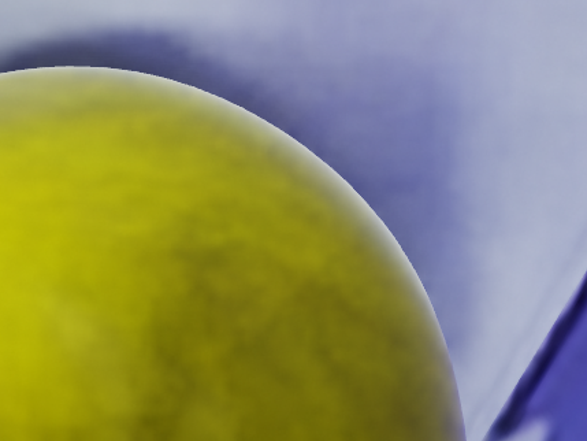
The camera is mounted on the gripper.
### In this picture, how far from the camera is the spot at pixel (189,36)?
about 4 in

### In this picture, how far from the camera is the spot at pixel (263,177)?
about 3 in

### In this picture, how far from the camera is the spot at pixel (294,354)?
about 3 in

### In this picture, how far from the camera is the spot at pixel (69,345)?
about 3 in

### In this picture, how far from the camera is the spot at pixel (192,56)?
about 4 in

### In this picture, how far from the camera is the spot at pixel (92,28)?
about 4 in

